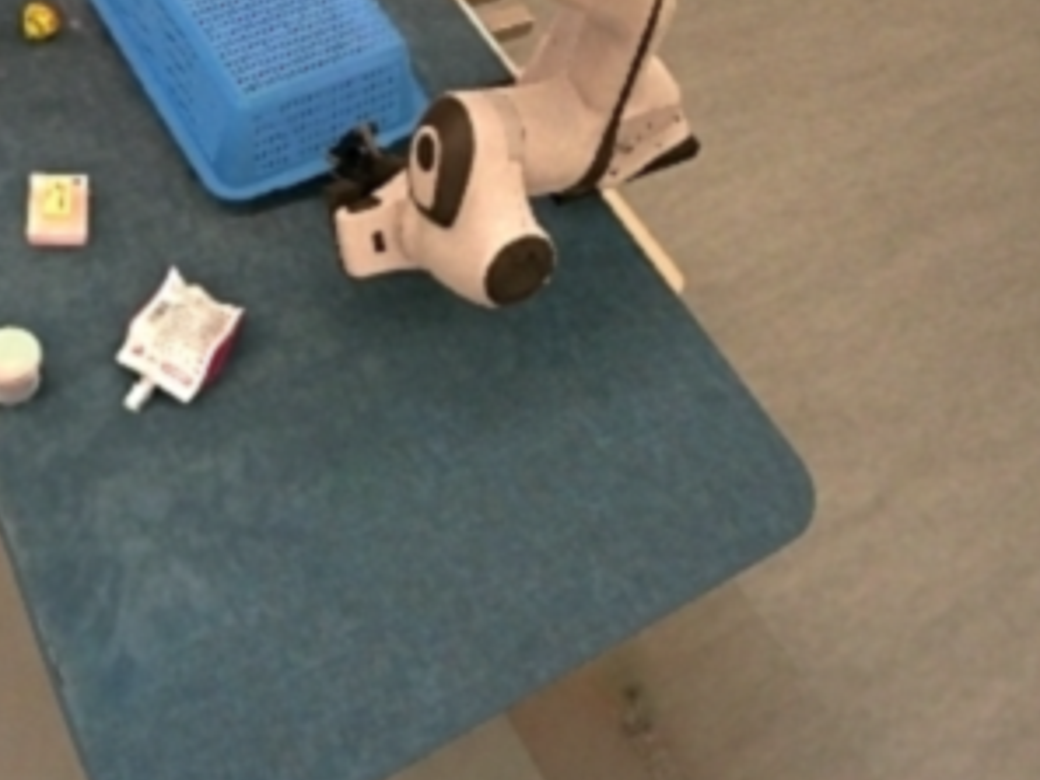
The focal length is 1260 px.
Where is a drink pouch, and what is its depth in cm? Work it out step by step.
Location: (180, 334)
Endpoints: (149, 388), (205, 294)
Span in pixels = sqrt((205 - 149)^2 + (388 - 294)^2) = 109 px
Physical span: about 10.1 cm
Depth = focal length * physical span / span in pixels = 1260 * 10.1 / 109 = 116.8 cm
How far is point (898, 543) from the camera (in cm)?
210.6
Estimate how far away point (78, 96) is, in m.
1.34
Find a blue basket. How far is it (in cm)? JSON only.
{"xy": [211, 152], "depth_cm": 128.1}
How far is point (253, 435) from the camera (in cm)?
114.7
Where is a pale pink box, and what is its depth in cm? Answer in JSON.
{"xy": [47, 236], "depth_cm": 121.0}
